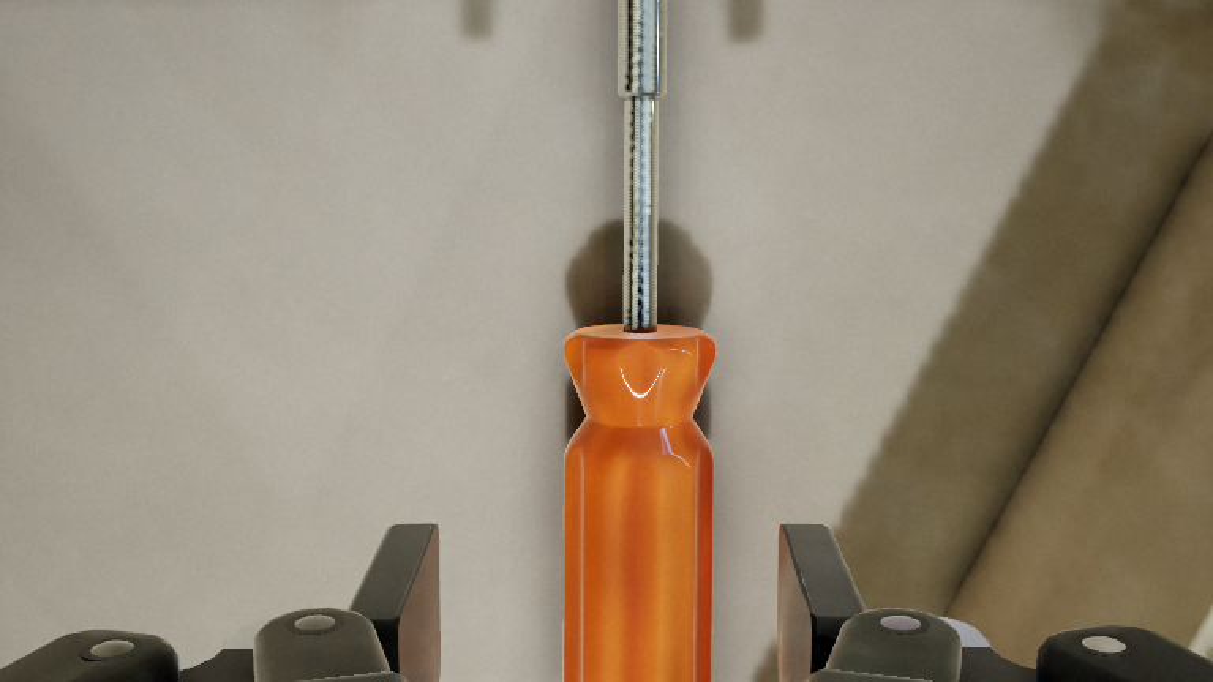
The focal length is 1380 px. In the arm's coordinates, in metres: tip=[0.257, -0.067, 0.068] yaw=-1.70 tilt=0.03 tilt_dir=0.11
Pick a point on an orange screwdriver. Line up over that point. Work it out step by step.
Orange screwdriver: pixel (646, 458)
Going straight down, the gripper lands at: (611, 464)
Gap right in the image ≈ 0.007 m
Gap up in the image ≈ 0.002 m
Image right, in the arm's axes = (cos(yaw), sin(yaw)) = (cos(-1.70), sin(-1.70)) = (-0.129, -0.992)
Image up, in the arm's axes = (-sin(yaw), cos(yaw)) = (0.992, -0.129)
Move = gap right × image right + gap up × image up = 0.007 × (-0.129, -0.992) + 0.002 × (0.992, -0.129) = (0.001, -0.007) m
New position = tip + move = (0.257, -0.067) + (0.001, -0.007) = (0.258, -0.074) m
Distance to move = √(0.001² + (-0.007)²) = 0.007 m
Lined up to begin with (within 0.02 m)? 0.007 < 0.02, so yes
